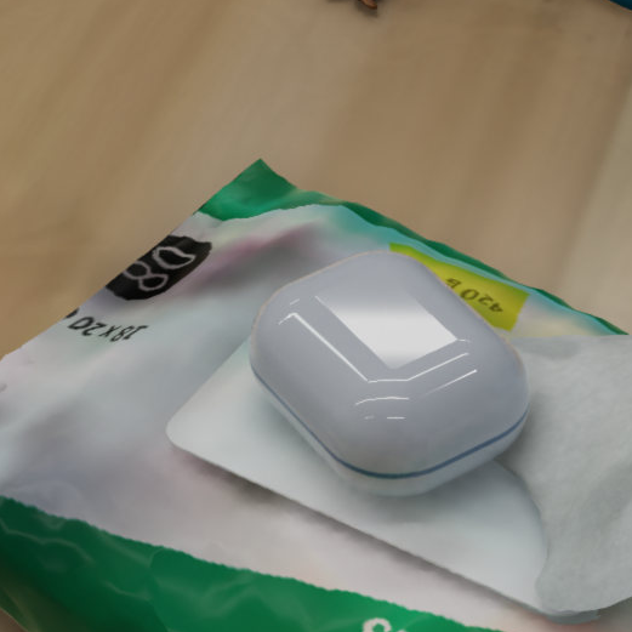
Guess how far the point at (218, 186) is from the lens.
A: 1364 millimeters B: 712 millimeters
B
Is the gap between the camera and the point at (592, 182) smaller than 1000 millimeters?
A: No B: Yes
B
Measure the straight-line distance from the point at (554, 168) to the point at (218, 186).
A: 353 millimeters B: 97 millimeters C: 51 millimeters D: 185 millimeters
B
